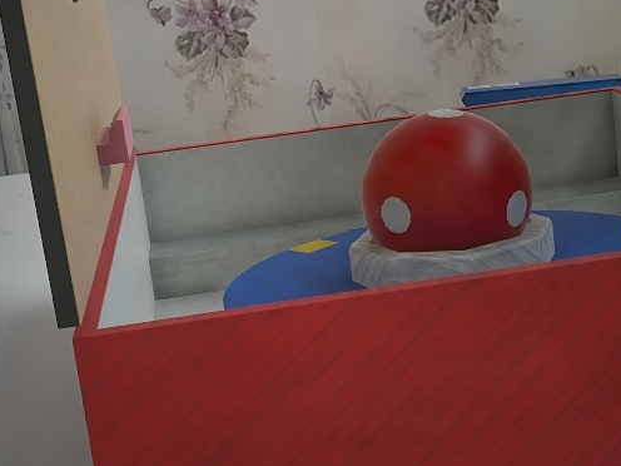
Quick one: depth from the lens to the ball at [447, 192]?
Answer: About 46.9cm.
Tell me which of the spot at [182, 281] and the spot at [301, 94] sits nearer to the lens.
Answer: The spot at [182, 281].
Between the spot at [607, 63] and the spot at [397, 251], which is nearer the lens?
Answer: The spot at [397, 251].
